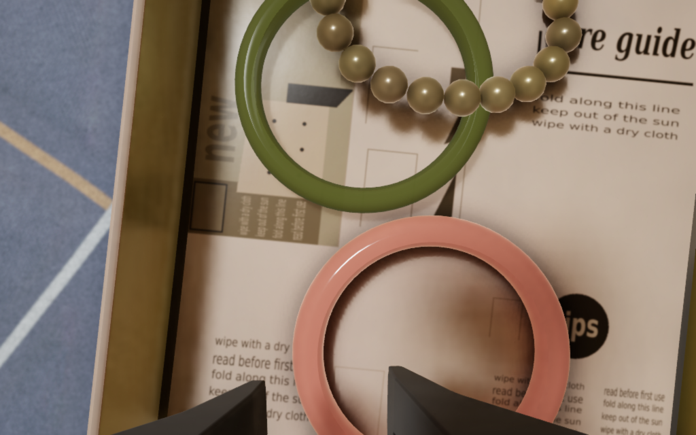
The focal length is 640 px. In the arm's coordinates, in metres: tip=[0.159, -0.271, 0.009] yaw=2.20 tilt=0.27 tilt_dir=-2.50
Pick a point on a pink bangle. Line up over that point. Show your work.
Pink bangle: pixel (545, 385)
Where the gripper would land: (334, 347)
Offset right in the image ≈ 0.056 m
Offset up in the image ≈ -0.006 m
Image right, in the arm's axes = (cos(yaw), sin(yaw)) = (cos(2.20), sin(2.20)) = (-0.589, 0.808)
Image up, in the arm's axes = (-sin(yaw), cos(yaw)) = (-0.808, -0.589)
Move = offset right × image right + offset up × image up = 0.056 × (-0.589, 0.808) + (-0.006) × (-0.808, -0.589) = (-0.028, 0.049) m
Target = tip + move = (0.159, -0.271) + (-0.028, 0.049) = (0.131, -0.222) m
Distance to move = √((-0.028)² + 0.049²) = 0.056 m
Lined up to begin with (within 0.02 m)? 0.056 ≥ 0.02, so no
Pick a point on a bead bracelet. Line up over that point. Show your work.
Bead bracelet: pixel (431, 94)
Where the gripper would land: (334, 347)
Offset right in the image ≈ 0.024 m
Offset up in the image ≈ 0.068 m
Image right, in the arm's axes = (cos(yaw), sin(yaw)) = (cos(2.20), sin(2.20)) = (-0.589, 0.808)
Image up, in the arm's axes = (-sin(yaw), cos(yaw)) = (-0.808, -0.589)
Move = offset right × image right + offset up × image up = 0.024 × (-0.589, 0.808) + 0.068 × (-0.808, -0.589) = (-0.069, -0.021) m
Target = tip + move = (0.159, -0.271) + (-0.069, -0.021) = (0.090, -0.292) m
Distance to move = √((-0.069)² + (-0.021)²) = 0.072 m
Lined up to begin with (within 0.02 m)? 0.072 ≥ 0.02, so no
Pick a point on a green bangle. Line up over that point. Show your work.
Green bangle: pixel (433, 172)
Where the gripper would land: (334, 347)
Offset right in the image ≈ 0.026 m
Offset up in the image ≈ 0.050 m
Image right, in the arm's axes = (cos(yaw), sin(yaw)) = (cos(2.20), sin(2.20)) = (-0.589, 0.808)
Image up, in the arm's axes = (-sin(yaw), cos(yaw)) = (-0.808, -0.589)
Move = offset right × image right + offset up × image up = 0.026 × (-0.589, 0.808) + 0.050 × (-0.808, -0.589) = (-0.056, -0.008) m
Target = tip + move = (0.159, -0.271) + (-0.056, -0.008) = (0.103, -0.279) m
Distance to move = √((-0.056)² + (-0.008)²) = 0.057 m
Lined up to begin with (within 0.02 m)? 0.057 ≥ 0.02, so no
